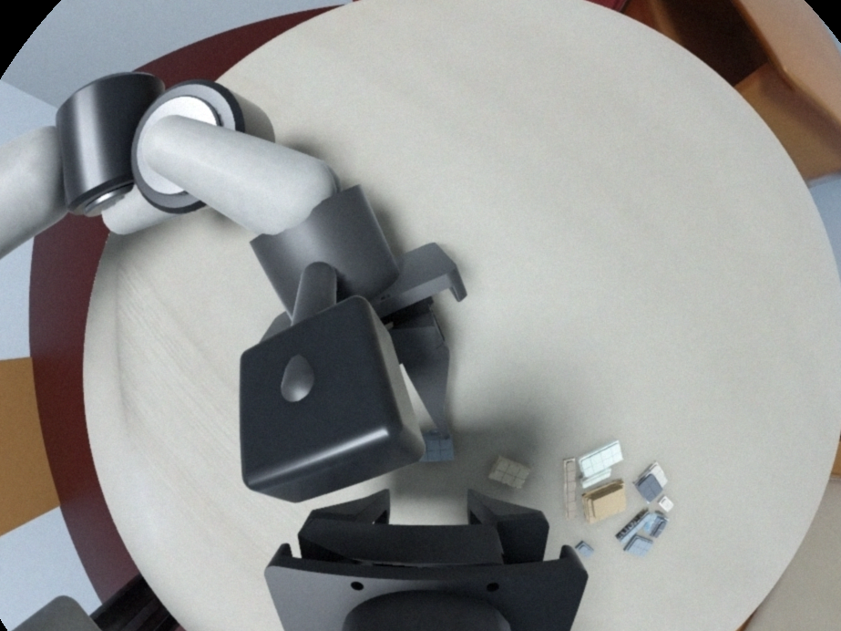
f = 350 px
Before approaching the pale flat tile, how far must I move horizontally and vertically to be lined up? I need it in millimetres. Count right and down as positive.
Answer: +112, -6
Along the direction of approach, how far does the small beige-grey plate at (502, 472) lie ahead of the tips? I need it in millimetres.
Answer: 23
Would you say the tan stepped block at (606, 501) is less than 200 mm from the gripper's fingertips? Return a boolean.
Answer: True
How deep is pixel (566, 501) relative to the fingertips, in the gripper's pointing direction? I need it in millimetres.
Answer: 22
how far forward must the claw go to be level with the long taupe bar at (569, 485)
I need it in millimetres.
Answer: 21
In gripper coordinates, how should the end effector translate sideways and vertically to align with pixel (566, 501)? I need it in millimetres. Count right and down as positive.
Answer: +95, +22
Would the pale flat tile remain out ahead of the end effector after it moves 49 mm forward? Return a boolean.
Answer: False
